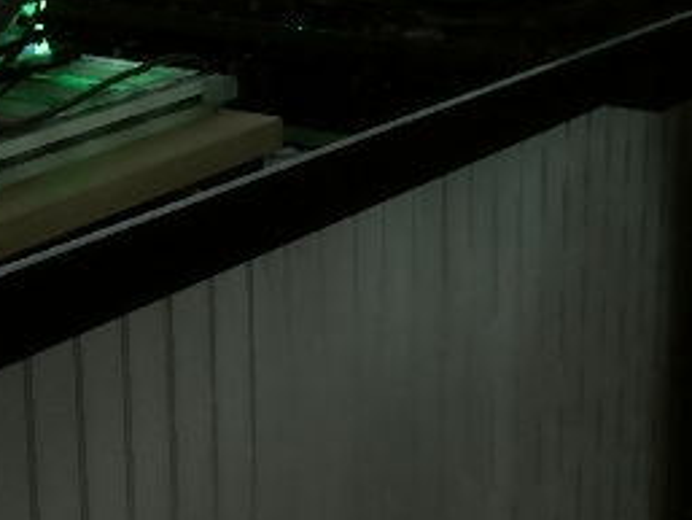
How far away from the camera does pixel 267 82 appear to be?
1.907m

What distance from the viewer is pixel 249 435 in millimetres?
1222

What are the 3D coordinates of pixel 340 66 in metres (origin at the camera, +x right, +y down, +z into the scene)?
(-0.005, -0.204, 1.865)

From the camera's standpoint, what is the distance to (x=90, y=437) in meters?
1.074

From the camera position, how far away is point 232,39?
76.00 inches

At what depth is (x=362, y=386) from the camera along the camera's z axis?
1.342 m

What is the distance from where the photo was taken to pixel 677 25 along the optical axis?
1721mm

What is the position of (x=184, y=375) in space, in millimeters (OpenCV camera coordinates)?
(-104, 74, 1146)

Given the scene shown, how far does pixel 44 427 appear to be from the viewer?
1.036m

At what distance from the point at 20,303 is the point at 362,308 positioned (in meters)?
0.392

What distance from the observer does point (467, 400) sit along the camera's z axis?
1491mm

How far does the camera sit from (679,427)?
192.3cm

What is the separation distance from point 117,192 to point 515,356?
0.372 meters

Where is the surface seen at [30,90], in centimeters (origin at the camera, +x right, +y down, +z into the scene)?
(-30.3, -16.3, 168.4)
